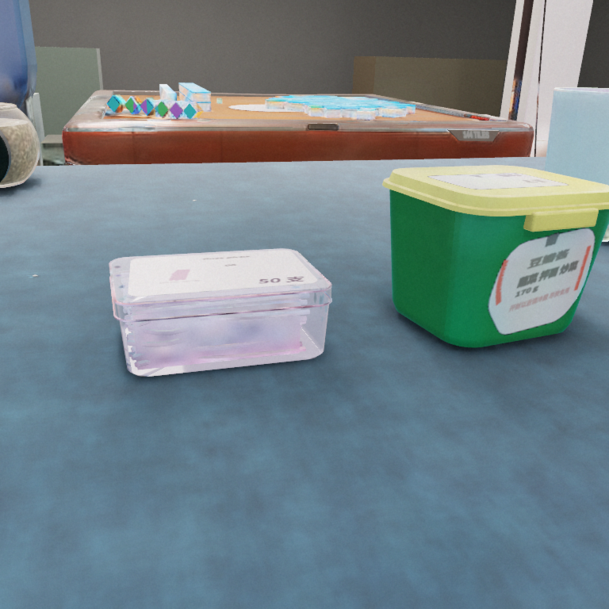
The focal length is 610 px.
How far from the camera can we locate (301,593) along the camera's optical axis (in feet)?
0.47

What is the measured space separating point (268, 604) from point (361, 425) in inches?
3.11

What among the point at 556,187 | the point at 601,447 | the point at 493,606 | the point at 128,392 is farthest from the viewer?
the point at 556,187

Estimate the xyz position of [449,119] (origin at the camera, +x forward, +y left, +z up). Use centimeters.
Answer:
(142.6, -34.1, 43.6)

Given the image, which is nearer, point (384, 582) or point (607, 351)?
point (384, 582)

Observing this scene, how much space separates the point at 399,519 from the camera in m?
0.17

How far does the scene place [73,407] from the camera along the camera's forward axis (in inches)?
8.38

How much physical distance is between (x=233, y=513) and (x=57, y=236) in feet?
0.98

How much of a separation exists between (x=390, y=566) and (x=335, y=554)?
0.01 m

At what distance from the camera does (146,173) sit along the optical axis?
626 millimetres

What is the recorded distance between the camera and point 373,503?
171 millimetres

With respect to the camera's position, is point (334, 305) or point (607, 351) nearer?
point (607, 351)

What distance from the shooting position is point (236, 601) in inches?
5.48

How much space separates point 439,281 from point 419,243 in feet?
0.06

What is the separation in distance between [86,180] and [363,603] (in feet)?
1.75

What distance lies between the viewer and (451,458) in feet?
0.63

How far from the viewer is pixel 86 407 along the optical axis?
0.21 m

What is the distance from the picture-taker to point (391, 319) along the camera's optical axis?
0.956 feet

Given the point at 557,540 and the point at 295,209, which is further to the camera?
the point at 295,209

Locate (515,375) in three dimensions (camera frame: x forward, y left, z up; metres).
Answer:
(0.243, -0.085, -0.029)

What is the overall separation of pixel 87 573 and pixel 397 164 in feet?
2.10

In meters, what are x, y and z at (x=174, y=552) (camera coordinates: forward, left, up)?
(0.152, 0.033, -0.062)

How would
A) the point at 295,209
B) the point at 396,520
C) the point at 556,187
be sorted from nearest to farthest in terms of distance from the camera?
1. the point at 396,520
2. the point at 556,187
3. the point at 295,209
